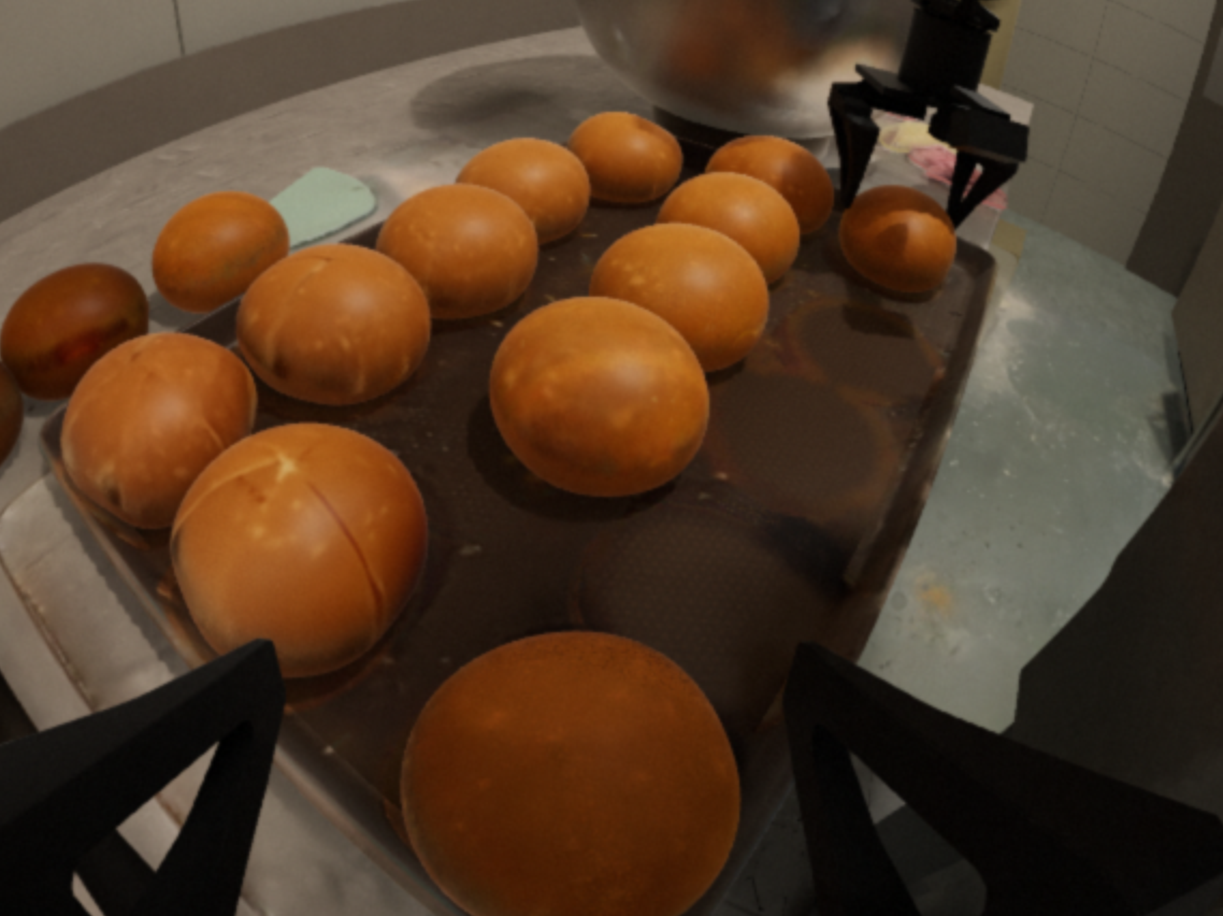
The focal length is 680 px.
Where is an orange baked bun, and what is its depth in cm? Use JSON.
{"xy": [559, 398], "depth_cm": 26.9}
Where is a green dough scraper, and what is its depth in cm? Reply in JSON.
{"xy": [306, 205], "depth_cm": 52.3}
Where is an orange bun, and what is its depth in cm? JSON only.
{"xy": [164, 437], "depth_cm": 25.1}
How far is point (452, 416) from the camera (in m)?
0.338
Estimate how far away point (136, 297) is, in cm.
35.6
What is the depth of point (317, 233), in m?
0.486
